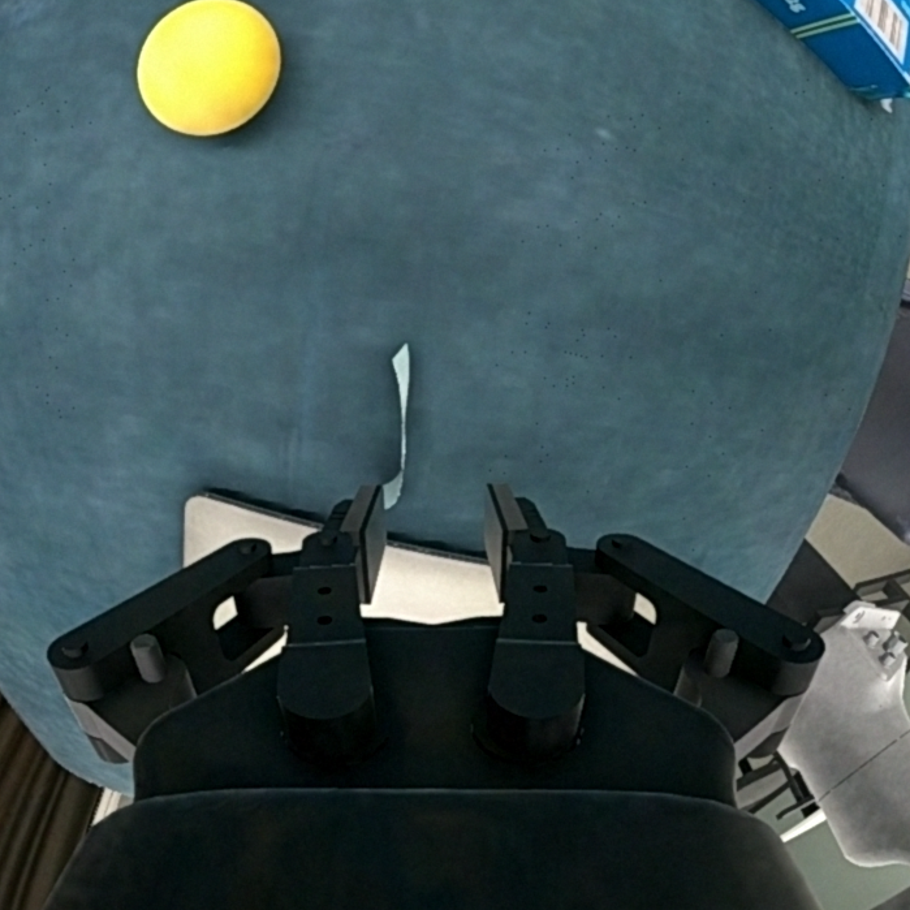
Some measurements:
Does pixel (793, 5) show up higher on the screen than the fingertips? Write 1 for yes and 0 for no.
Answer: 1
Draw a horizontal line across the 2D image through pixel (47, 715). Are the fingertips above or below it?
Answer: above
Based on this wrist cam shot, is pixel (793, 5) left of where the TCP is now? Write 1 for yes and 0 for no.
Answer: 0
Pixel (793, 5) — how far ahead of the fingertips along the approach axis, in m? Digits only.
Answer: 0.015
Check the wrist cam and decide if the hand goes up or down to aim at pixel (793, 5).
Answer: up
